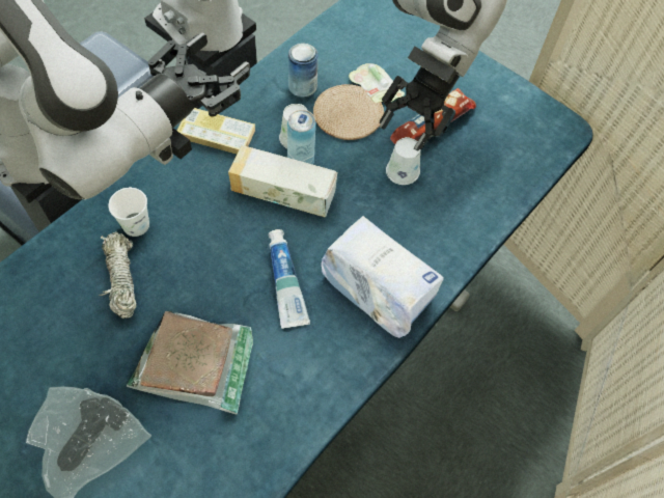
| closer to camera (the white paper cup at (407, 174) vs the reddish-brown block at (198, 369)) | the reddish-brown block |
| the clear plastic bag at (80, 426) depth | 4.0 feet |
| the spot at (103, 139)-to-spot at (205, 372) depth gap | 1.0 feet |
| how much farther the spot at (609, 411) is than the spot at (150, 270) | 1.1 feet |
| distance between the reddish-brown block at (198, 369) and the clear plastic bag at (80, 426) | 0.7 feet |
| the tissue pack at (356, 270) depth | 4.3 feet |
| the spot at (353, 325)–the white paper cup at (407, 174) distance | 1.1 feet |
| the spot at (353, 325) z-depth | 4.5 feet |
